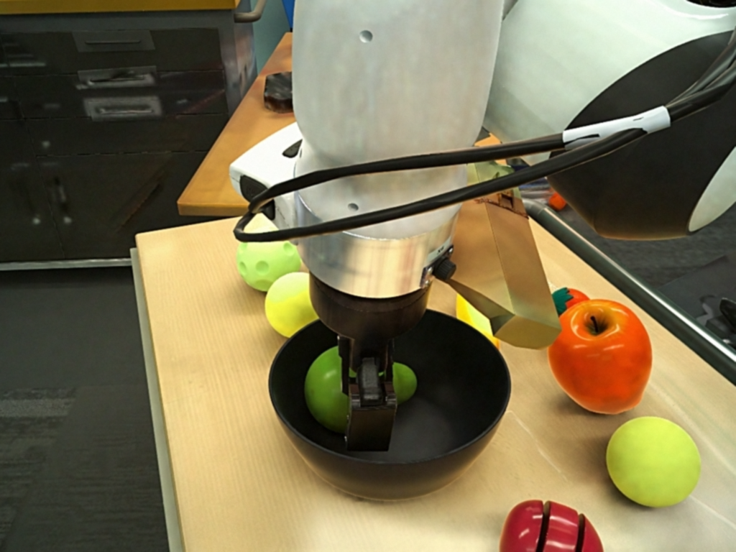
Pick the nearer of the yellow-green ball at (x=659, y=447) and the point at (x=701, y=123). the point at (x=701, y=123)
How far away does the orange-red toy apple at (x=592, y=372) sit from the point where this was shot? 0.49 m
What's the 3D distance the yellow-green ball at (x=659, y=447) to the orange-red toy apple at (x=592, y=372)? 0.07 m
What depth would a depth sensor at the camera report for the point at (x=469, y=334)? 0.53 m
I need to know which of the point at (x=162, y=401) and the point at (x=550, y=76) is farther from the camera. the point at (x=162, y=401)
